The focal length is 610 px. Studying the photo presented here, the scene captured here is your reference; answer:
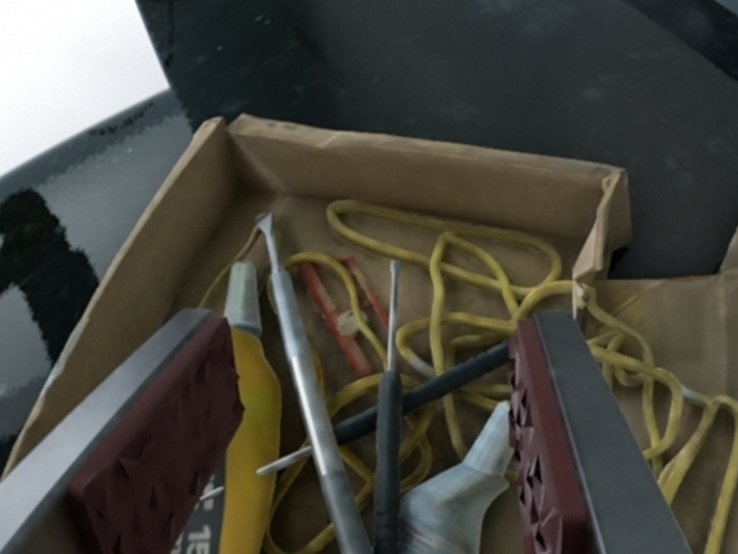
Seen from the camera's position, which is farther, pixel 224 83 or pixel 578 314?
pixel 224 83

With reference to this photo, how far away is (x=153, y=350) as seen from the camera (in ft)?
0.236

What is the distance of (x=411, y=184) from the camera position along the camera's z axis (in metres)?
0.171

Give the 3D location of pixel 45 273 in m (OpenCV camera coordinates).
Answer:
(-0.116, 0.000, 0.199)

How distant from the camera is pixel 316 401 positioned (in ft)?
0.431

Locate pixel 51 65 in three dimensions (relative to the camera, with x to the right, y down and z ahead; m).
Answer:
(-0.171, -0.108, 0.283)

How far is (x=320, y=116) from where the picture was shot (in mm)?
222

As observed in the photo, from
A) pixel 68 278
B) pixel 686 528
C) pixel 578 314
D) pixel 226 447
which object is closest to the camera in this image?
pixel 226 447

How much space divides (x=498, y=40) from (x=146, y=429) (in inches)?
8.75

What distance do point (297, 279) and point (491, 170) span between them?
62 millimetres

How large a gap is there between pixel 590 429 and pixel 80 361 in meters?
0.124

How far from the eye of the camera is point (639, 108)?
20.2 centimetres

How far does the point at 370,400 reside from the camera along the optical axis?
0.148m

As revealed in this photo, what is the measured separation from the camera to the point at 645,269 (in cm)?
16.4

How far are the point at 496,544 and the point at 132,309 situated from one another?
0.108 m

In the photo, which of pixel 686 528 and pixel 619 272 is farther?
pixel 619 272

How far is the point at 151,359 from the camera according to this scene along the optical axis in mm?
70
